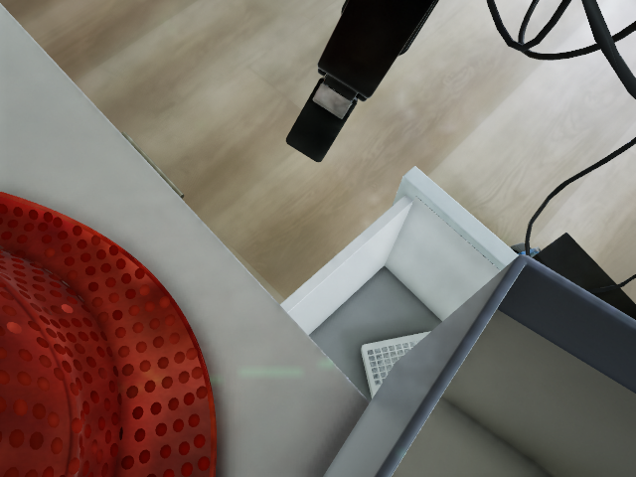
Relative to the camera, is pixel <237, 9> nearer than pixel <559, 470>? No.
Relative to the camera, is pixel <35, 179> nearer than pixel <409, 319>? Yes.
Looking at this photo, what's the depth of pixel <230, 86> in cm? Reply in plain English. 99.8 centimetres or so.
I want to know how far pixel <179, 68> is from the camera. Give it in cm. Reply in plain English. 101.5 centimetres, roughly.
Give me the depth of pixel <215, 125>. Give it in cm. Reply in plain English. The depth is 95.9 centimetres.
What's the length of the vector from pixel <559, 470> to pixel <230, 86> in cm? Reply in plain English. Just about 96.7 centimetres.
